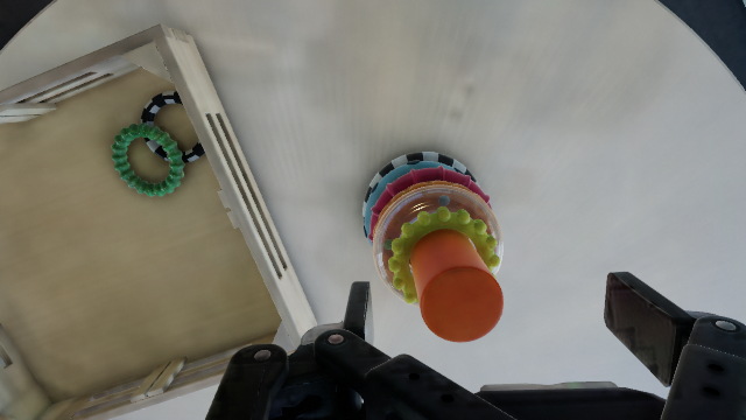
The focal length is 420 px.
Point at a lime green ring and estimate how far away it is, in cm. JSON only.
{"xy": [415, 233], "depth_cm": 24.8}
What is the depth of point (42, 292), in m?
0.40
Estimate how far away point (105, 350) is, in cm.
41.7
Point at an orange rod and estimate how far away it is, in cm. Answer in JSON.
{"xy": [451, 313], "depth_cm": 19.5}
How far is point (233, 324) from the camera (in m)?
0.41
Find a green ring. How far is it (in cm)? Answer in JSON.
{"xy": [156, 134], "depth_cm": 34.7}
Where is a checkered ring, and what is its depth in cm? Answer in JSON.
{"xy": [171, 96], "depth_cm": 34.8}
